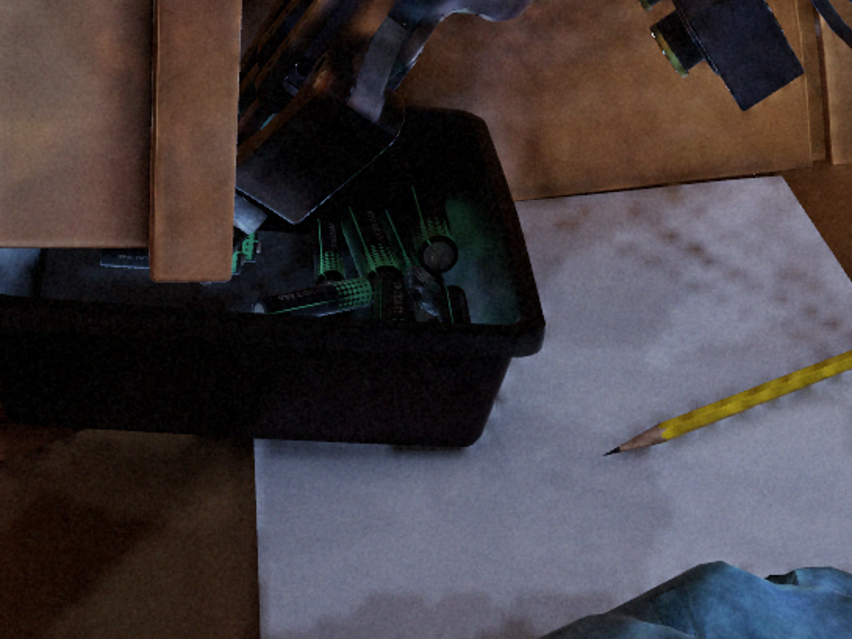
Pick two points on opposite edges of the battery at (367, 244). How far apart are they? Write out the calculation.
True span ≈ 1.5 cm
Opposite edges: (350, 252), (387, 236)
Apparent span = √((387 - 350)² + (252 - 236)²) = 40 px
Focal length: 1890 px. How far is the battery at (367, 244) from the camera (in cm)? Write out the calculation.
Distance = focal length · true span / apparent span = 1890 · 1.5 / 40 = 70.9 cm
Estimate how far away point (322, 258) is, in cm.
66.9
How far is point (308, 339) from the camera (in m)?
0.549
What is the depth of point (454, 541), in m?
0.547
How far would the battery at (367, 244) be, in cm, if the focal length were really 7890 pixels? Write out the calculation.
Distance = focal length · true span / apparent span = 7890 · 1.5 / 40 = 295.9 cm
